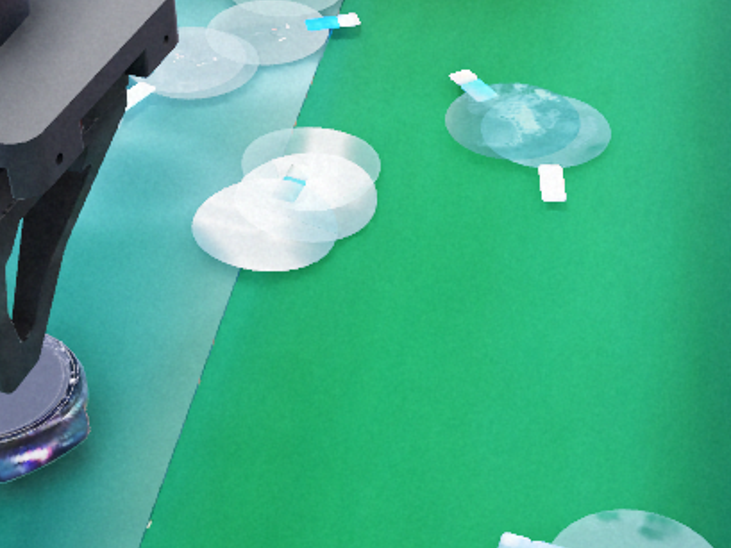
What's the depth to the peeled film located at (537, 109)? approximately 50.6 centimeters
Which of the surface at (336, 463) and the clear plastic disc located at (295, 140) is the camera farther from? the clear plastic disc located at (295, 140)
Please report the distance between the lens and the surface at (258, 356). approximately 42.3 centimeters
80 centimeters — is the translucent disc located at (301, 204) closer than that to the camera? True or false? true
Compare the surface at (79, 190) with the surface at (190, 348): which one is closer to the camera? the surface at (79, 190)
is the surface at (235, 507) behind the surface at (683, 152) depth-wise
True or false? false
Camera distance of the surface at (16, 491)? approximately 38.4 centimeters
